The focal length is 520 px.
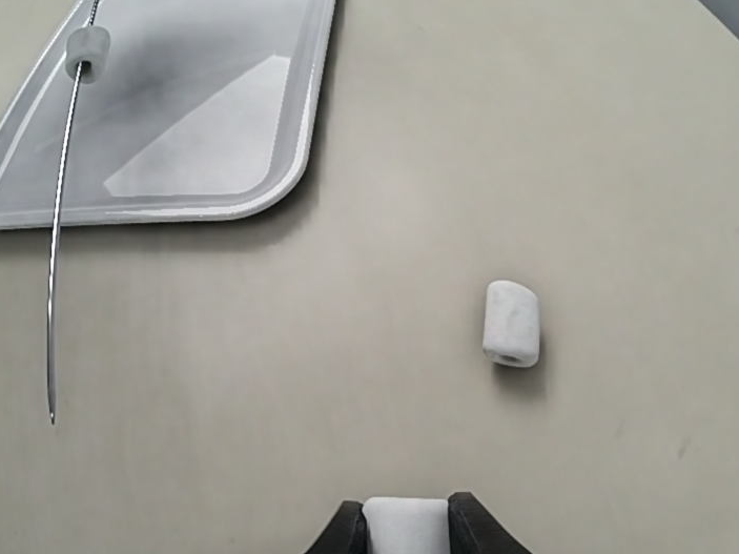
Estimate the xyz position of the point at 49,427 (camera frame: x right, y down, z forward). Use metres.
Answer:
(-0.125, 0.058, 0.170)

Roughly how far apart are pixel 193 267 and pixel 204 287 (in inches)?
0.43

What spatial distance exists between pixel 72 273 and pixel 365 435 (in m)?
0.14

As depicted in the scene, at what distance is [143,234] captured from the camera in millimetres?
210

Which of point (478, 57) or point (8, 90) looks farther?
point (8, 90)

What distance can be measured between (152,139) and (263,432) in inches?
5.93

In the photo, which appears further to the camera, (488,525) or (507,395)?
(507,395)

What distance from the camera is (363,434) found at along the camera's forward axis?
0.17 m

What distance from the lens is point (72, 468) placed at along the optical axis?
0.16 metres

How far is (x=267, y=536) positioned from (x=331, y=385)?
0.06m

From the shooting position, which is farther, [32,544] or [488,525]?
[32,544]

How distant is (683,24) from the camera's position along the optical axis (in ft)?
0.90

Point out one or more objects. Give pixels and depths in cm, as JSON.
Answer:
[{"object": "metal skewer", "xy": [76, 88], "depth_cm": 17.7}]

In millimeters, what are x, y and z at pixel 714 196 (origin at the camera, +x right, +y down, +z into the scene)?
(163, -40, 207)

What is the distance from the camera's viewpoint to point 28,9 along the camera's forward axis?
1.086 ft

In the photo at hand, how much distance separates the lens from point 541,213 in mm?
205

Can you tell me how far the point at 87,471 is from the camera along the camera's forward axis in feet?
0.53

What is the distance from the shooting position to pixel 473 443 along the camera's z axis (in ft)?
0.54
